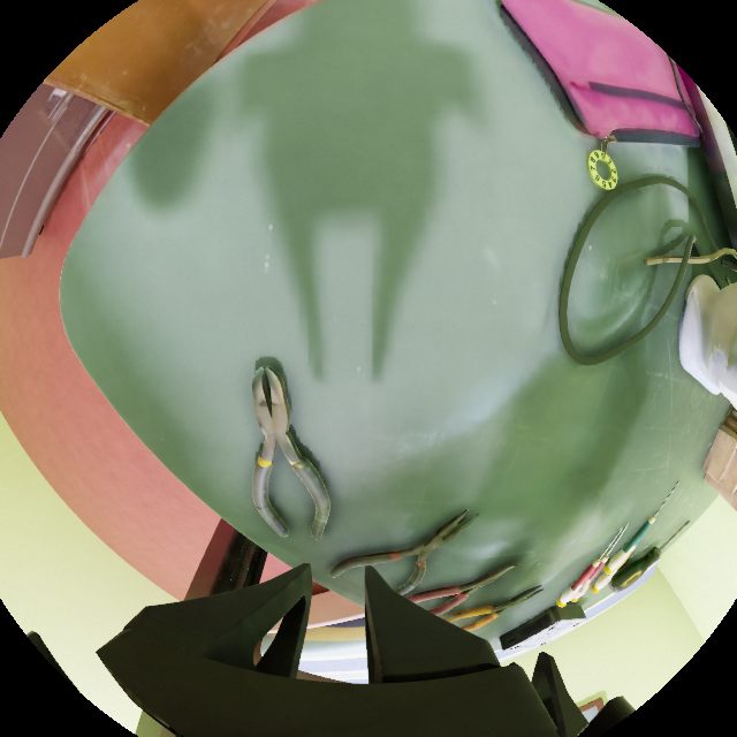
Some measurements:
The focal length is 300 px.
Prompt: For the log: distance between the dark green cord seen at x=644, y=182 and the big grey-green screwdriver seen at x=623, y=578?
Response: 43.0 centimeters.

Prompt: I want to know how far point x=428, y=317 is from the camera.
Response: 12.5 centimeters.

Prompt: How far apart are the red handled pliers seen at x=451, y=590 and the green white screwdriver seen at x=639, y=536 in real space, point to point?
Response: 22.7 centimeters.

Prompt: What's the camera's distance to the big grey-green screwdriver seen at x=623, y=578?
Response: 21.4 centimeters.

